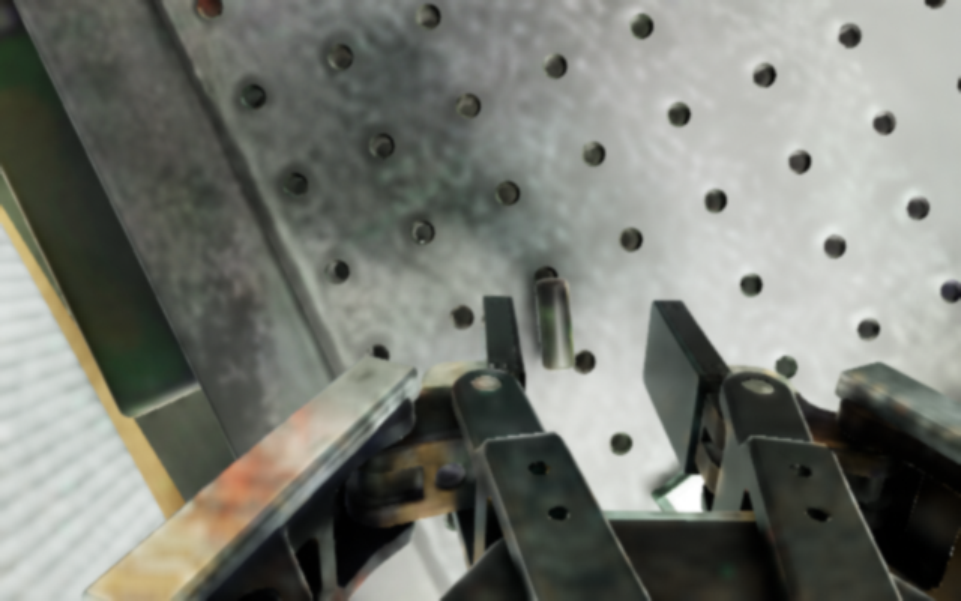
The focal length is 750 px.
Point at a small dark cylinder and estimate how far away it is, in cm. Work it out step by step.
Pixel: (551, 346)
Edges: (551, 278), (559, 371)
Size in pixels = sqrt((559 - 551)**2 + (371 - 278)**2) = 93 px
Real size ~ 2.5 cm
Distance = focal length * real size / size in pixels = 750 * 2.5 / 93 = 20.2 cm
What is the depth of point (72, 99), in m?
0.208
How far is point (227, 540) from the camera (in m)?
0.085
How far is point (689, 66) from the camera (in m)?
0.202
